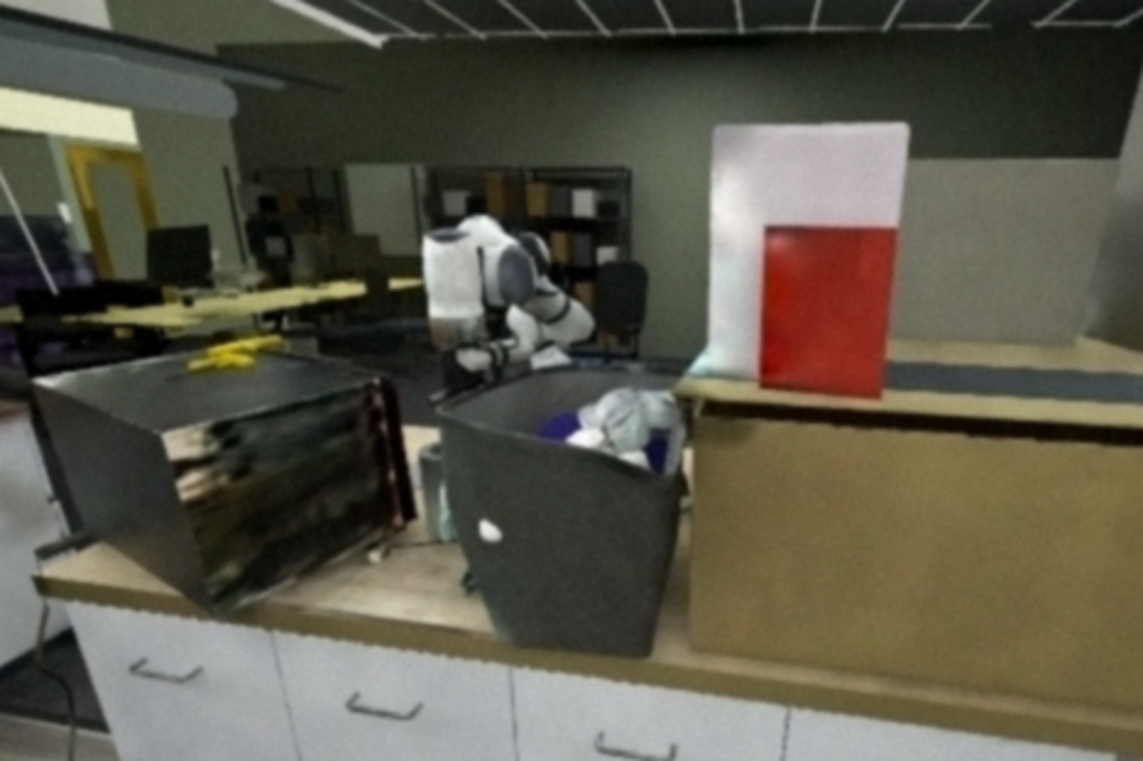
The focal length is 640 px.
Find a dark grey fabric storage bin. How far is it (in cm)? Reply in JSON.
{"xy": [554, 517], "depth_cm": 70.9}
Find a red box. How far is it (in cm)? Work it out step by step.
Location: (801, 351)
Endpoints: (824, 393), (831, 228)
Size in pixels = sqrt((831 - 824)^2 + (393 - 228)^2) = 165 px
Real size ≈ 16.7 cm
Distance = focal length * real size / size in pixels = 640 * 16.7 / 165 = 64.8 cm
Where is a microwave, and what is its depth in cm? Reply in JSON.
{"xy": [199, 451], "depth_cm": 78.9}
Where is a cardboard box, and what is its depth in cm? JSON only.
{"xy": [1029, 502], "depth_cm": 66.3}
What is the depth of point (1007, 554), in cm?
68.9
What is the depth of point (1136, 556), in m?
0.66
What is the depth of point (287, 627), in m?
0.91
